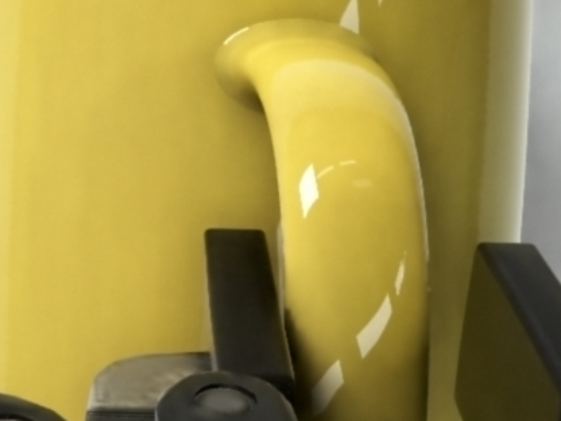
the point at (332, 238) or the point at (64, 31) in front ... The point at (332, 238)
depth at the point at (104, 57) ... 18.2 cm
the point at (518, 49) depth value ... 20.3 cm
